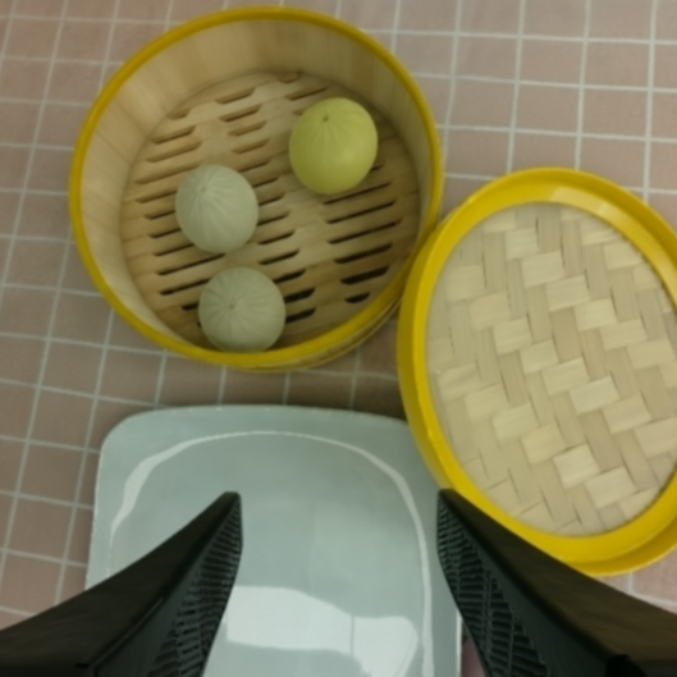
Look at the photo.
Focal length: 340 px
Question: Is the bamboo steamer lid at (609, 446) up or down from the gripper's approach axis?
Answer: down

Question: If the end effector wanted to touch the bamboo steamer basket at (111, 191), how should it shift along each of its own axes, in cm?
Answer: 15.3 left, 14.2 up, 14.3 forward

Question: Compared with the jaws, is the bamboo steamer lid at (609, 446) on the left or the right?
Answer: right

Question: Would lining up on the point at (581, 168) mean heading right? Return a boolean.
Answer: true

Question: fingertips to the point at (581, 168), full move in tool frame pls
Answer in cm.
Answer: 18.0 right, 16.3 up, 16.5 forward

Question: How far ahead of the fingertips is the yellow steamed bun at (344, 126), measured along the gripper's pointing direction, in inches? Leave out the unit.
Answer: 4.3

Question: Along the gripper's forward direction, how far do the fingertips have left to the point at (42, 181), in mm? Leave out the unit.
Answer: 193

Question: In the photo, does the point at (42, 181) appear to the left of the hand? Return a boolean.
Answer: true

